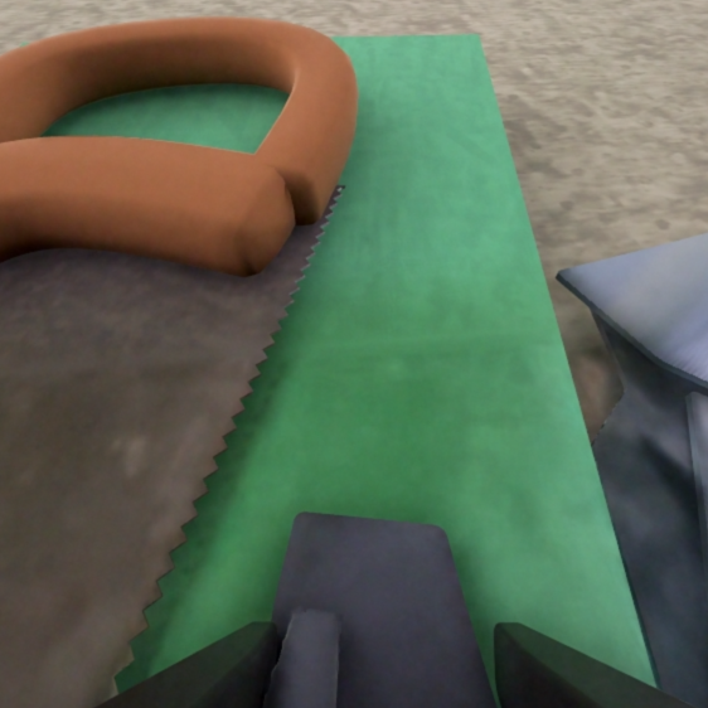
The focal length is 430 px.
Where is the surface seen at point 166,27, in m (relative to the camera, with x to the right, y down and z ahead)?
(-0.076, -0.133, 0.178)

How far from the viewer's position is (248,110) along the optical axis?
183 millimetres

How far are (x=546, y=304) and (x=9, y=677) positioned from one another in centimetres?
13.6

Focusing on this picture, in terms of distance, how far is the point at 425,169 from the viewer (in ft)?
0.515

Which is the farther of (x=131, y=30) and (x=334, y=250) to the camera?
(x=131, y=30)

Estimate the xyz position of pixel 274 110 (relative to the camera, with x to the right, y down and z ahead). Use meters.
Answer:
(-0.033, -0.103, 0.183)

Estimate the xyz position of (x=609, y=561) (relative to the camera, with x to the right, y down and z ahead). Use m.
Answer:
(0.049, 0.040, 0.083)

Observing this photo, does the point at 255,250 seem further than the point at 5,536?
Yes

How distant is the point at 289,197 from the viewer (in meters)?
0.123

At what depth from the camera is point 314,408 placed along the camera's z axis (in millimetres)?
103

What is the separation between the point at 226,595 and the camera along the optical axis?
0.081m

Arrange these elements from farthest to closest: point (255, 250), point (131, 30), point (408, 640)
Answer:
point (131, 30)
point (255, 250)
point (408, 640)

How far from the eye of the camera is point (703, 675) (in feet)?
0.249

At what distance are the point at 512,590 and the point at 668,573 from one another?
0.115 ft

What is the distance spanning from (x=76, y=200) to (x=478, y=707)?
0.143m

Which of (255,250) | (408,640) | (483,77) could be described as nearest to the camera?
(408,640)

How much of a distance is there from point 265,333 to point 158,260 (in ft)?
0.140

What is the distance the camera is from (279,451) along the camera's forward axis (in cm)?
9.7

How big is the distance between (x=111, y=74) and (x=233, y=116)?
0.167 feet

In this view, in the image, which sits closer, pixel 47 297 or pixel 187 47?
pixel 47 297

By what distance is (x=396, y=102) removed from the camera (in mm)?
185

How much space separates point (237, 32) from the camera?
0.577 feet

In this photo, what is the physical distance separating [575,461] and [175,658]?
3.38 inches
